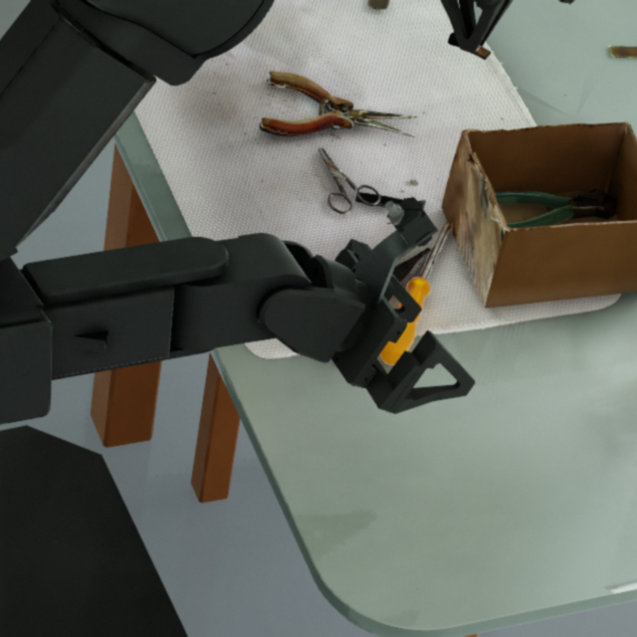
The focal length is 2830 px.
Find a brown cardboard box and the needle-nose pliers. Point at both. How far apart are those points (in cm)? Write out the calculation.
Brown cardboard box: pixel (528, 163), depth ≈ 254.4 cm
Needle-nose pliers: pixel (331, 104), depth ≈ 261.2 cm
Difference in the image plane ≈ 19.0 cm
Depth difference = 261.2 - 254.4 = 6.8 cm
Distance = sqrt(difference in the image plane^2 + depth difference^2) = sqrt(19.0^2 + 6.8^2) = 20.2 cm
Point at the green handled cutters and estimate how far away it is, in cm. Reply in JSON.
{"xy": [587, 203], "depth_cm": 255.3}
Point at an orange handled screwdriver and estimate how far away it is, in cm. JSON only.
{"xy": [413, 286], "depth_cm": 244.1}
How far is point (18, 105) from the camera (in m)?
1.90
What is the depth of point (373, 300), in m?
2.15
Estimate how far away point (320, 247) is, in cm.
248.4
